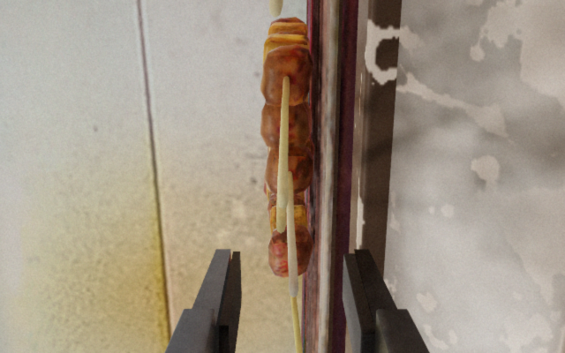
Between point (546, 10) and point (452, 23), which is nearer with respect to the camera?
point (546, 10)

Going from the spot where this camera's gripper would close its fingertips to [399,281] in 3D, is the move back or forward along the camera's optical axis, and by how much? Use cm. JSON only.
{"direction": "forward", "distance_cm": 4.5}

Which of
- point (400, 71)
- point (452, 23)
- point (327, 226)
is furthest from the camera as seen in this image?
point (327, 226)

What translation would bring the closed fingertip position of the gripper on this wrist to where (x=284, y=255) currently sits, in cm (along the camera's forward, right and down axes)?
(12.1, -0.2, 0.9)

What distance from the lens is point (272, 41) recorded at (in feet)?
0.88

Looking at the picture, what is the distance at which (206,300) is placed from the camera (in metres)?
0.15

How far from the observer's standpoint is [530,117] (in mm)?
167

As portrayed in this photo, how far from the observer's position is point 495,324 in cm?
19.6

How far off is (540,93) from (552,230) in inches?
1.45

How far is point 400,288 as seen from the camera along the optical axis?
0.23 m

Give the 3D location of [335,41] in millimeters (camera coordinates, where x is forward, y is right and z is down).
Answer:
(201, 17, -42)

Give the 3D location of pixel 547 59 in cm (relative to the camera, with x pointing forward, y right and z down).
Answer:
(15.9, 6.5, -2.9)

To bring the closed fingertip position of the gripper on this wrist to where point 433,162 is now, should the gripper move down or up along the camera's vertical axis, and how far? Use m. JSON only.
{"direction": "up", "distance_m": 0.032}

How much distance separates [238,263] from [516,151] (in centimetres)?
8.0

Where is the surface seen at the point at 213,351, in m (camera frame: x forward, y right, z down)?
(0.134, -0.014, 0.036)

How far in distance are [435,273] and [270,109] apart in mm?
100

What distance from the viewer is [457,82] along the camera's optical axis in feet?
0.60

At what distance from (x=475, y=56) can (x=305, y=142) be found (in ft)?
0.36

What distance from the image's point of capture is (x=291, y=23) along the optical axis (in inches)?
12.03

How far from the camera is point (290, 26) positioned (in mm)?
300

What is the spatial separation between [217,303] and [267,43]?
147mm

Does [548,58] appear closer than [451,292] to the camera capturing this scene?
Yes

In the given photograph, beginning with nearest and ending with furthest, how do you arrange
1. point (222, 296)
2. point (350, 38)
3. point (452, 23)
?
point (222, 296) → point (452, 23) → point (350, 38)

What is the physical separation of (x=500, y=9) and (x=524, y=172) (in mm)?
43

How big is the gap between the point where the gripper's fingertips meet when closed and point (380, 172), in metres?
0.05

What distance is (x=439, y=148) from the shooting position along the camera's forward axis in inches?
7.67

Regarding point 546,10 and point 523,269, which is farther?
point 523,269
